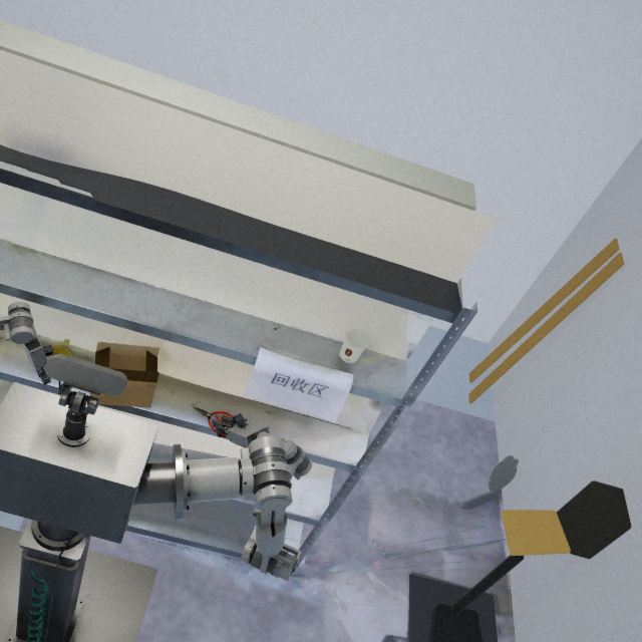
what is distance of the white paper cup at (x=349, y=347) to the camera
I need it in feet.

7.2

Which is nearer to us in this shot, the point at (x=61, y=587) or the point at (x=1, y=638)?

point at (x=61, y=587)

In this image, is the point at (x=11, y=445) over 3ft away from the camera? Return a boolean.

True

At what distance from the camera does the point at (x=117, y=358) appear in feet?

7.6

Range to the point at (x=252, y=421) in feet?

7.4

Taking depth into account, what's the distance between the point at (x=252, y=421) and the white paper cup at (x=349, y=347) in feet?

1.3

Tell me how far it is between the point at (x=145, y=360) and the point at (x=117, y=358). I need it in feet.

0.3

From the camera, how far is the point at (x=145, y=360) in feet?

7.7

